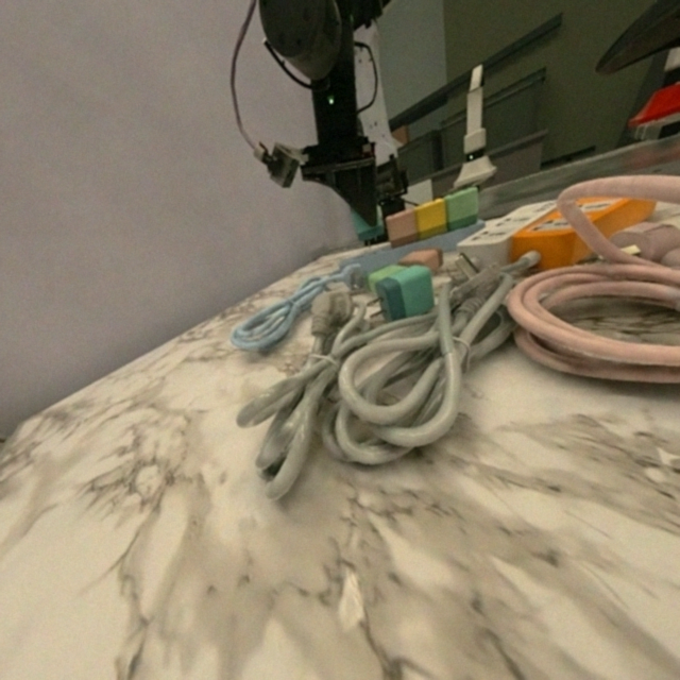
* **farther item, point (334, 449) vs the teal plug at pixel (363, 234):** teal plug at pixel (363, 234)
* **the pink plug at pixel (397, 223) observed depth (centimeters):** 32.8
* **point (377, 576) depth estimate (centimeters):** 7.3
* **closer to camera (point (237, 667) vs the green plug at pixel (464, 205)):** point (237, 667)
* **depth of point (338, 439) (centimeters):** 10.2
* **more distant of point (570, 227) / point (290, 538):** point (570, 227)
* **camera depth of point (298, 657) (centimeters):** 6.5
